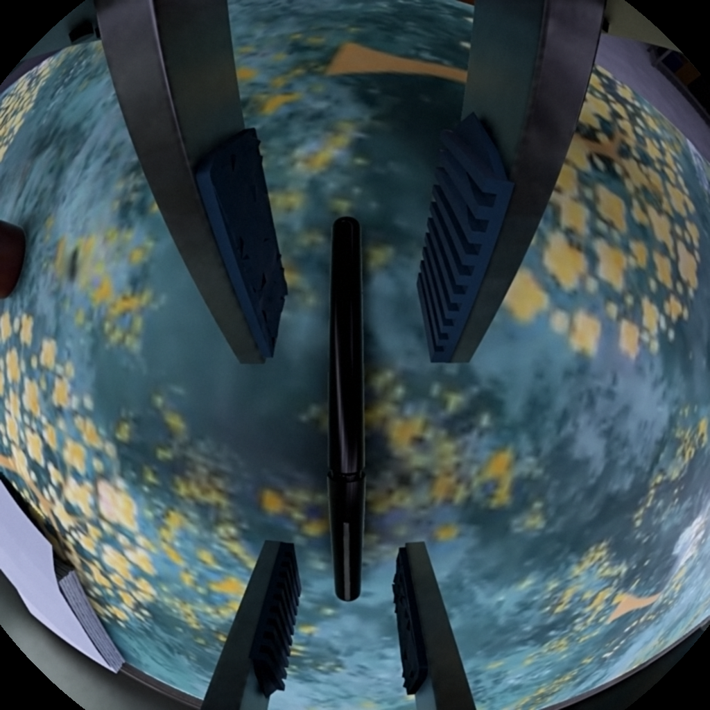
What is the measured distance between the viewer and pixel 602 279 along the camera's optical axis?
0.098 metres

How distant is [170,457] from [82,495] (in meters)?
0.075

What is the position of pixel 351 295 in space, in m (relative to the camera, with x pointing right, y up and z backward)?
(-0.001, 0.017, -0.088)

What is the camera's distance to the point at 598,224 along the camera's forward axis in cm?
9.7

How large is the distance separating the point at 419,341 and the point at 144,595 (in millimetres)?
195

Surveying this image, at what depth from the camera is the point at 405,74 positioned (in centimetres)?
9.4

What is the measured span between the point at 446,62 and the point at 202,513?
0.228m

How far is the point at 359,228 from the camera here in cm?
9.0

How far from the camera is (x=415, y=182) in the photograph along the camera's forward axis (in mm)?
97

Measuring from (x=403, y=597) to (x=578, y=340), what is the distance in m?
0.108

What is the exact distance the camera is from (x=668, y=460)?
0.100 meters

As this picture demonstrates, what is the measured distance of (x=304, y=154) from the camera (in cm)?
9.6

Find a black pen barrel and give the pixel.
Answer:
(341, 310)

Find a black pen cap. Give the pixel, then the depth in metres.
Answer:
(343, 560), 0.089 metres

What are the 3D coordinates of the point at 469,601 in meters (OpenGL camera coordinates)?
(0.053, -0.114, -0.103)

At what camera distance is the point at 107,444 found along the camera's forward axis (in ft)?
0.329
